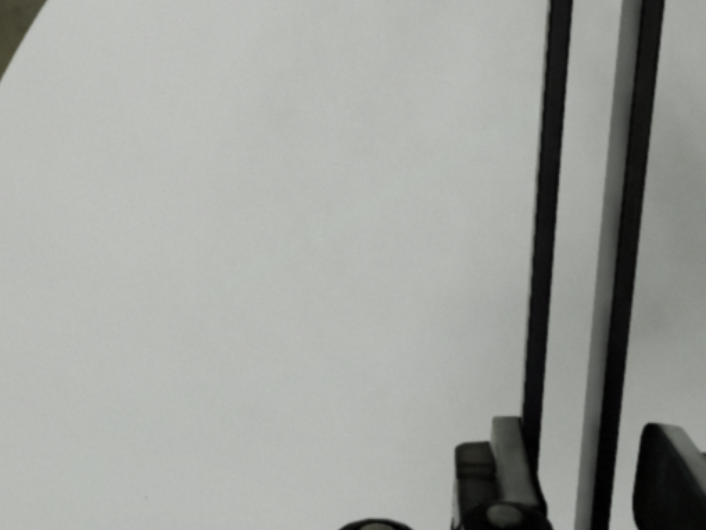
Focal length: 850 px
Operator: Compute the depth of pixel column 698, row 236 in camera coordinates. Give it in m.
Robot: 0.368
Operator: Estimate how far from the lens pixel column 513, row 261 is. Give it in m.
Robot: 0.388
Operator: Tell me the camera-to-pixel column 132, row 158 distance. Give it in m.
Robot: 0.412
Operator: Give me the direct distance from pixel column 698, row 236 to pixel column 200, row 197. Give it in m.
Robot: 0.230
